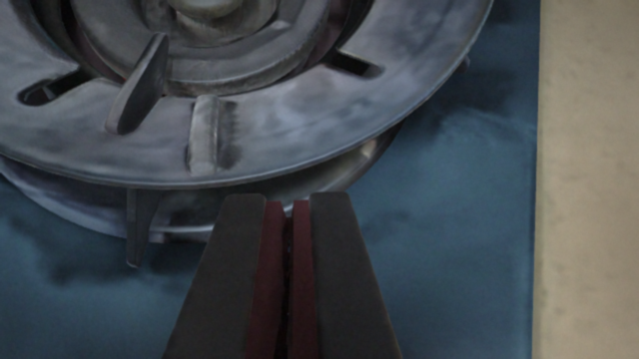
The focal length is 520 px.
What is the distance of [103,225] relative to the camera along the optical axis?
228 millimetres

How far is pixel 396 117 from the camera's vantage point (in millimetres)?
173

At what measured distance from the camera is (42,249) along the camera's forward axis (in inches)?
8.88

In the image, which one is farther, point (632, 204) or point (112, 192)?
point (632, 204)

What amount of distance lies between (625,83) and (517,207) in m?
0.11

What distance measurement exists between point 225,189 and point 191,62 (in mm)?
59

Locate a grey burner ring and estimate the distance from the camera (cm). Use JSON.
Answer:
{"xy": [408, 38], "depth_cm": 19.9}

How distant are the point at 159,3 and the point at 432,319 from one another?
0.20 meters

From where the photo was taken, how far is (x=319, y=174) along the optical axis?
24.3 centimetres

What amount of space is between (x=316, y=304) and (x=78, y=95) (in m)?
0.17

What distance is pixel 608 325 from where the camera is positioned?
0.24 meters

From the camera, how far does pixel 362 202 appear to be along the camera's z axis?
9.59 inches

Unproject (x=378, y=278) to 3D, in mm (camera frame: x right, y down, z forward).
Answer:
(26, 44, 230)

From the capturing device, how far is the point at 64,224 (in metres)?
0.23

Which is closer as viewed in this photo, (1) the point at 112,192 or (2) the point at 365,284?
(2) the point at 365,284

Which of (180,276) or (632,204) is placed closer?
(180,276)

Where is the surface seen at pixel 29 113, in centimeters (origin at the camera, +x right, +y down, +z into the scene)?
(-9.6, -2.2, 17.4)

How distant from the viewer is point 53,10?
232 millimetres
